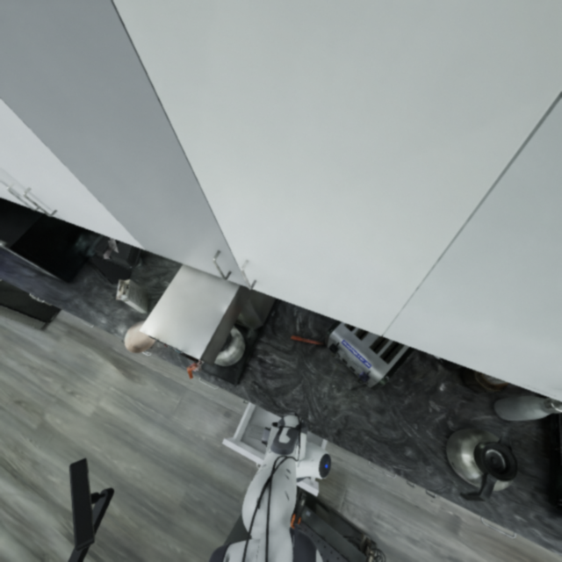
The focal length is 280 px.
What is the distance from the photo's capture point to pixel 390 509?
1562 millimetres

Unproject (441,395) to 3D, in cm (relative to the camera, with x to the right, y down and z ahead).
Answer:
(60.5, 43.2, 103.9)

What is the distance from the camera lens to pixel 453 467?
0.916 m

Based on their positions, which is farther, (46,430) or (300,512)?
(46,430)

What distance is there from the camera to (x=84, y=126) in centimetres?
47.0

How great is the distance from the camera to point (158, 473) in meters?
1.766

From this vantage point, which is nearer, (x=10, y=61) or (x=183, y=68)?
(x=183, y=68)

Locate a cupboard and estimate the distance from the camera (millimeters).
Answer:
[72,99], 422 millimeters

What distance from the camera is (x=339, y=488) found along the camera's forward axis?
1.631 m

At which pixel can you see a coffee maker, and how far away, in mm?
[203, 323], 800 mm

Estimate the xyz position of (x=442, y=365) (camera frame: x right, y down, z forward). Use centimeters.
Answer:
(63.6, 33.5, 108.7)

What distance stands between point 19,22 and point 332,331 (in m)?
0.984

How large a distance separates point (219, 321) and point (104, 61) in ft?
1.977

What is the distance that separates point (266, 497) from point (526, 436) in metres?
0.971

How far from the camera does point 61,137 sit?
0.532 m

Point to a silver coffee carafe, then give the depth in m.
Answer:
(476, 472), 0.831 m

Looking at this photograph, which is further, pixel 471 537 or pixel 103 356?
pixel 103 356

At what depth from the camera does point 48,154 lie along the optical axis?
61.6 centimetres

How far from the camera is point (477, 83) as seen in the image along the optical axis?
0.209m

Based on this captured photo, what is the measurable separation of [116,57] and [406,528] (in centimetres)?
220.3

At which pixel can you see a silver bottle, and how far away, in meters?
(510, 407), 0.909 meters
